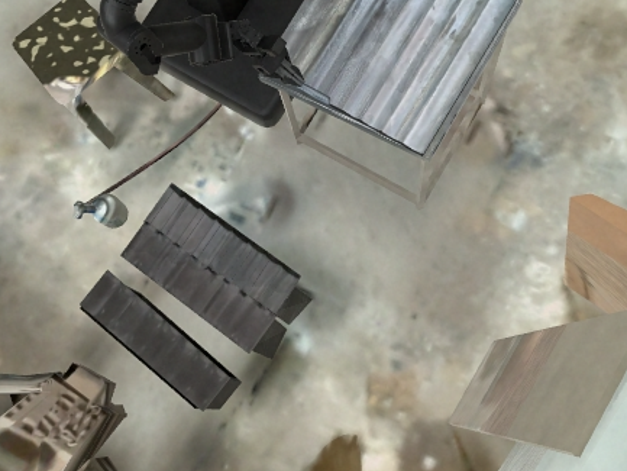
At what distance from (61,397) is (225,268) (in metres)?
0.630

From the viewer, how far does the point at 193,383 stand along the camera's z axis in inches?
100.00

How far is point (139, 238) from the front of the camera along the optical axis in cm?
264.3

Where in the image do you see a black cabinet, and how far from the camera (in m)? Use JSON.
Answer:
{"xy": [217, 300], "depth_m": 2.582}

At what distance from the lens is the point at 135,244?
264.1 cm

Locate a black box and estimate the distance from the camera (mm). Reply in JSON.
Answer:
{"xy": [187, 370], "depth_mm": 2550}

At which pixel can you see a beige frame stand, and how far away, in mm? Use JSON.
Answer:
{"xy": [424, 190], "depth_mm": 2763}

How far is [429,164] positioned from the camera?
2476 mm

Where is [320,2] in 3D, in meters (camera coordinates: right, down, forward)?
(0.019, -0.623, 2.393)

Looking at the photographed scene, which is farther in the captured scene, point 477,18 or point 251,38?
point 477,18

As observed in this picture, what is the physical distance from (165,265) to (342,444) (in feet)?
2.663

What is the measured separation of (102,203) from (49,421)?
0.742m

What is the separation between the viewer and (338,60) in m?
2.356

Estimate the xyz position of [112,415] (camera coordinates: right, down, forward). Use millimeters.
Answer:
(-603, 538, 2669)

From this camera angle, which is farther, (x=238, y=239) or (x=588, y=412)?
(x=238, y=239)

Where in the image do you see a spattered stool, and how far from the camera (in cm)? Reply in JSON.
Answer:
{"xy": [71, 55], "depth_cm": 275.7}

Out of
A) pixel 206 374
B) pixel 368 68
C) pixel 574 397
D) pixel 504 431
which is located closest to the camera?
pixel 574 397

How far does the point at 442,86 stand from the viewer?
7.605 feet

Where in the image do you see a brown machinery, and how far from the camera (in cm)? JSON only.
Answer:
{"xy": [67, 412], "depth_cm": 263.0}

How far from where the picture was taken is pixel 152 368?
8.460 ft

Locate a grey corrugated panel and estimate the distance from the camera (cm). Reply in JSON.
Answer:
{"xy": [432, 25], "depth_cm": 235.6}

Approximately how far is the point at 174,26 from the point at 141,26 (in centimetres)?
16.0

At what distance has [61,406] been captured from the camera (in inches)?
103.85
